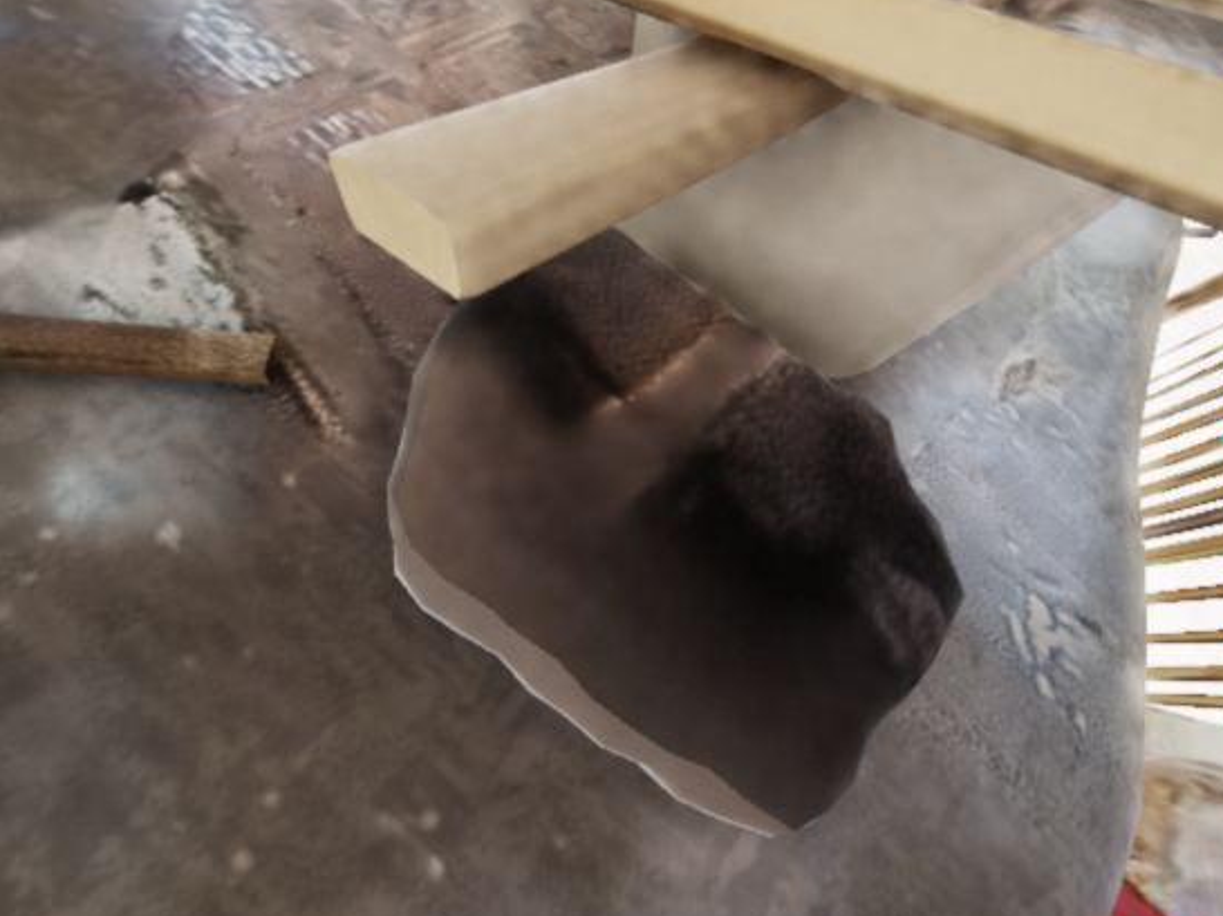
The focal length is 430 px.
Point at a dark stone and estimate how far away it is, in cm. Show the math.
Location: (632, 527)
Edge pixels: (426, 354), (909, 698)
Span in pixels = √((909 - 426)² + (698 - 354)²) = 593 px
True span ≈ 11.3 cm
Depth = focal length × true span / span in pixels = 430 × 11.3 / 593 = 8.2 cm
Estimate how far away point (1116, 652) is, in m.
0.156
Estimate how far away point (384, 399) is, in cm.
13.1
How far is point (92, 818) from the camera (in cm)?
8.7
